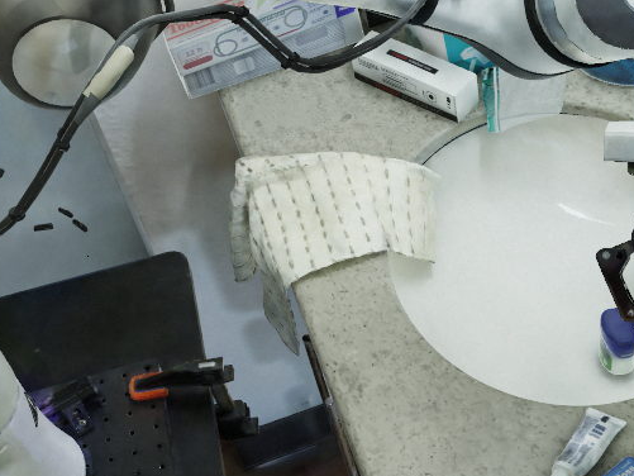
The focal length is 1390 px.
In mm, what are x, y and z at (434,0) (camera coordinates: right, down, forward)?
(88, -176, 1046)

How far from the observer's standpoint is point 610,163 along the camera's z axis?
5.285 feet

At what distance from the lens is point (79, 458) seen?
52.88 inches

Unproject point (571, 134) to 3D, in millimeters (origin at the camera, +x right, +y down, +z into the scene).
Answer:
(293, -118, 1610)

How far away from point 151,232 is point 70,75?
3.506 feet

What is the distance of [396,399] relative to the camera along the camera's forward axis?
4.400ft

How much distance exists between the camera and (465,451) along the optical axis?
128.7 centimetres

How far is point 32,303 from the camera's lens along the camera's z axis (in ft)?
5.173

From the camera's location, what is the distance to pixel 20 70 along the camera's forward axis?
86.0 cm

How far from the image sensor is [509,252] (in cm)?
160.0

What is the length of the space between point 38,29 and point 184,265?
74.5 centimetres

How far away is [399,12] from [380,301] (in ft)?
1.470

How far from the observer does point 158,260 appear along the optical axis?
1584mm
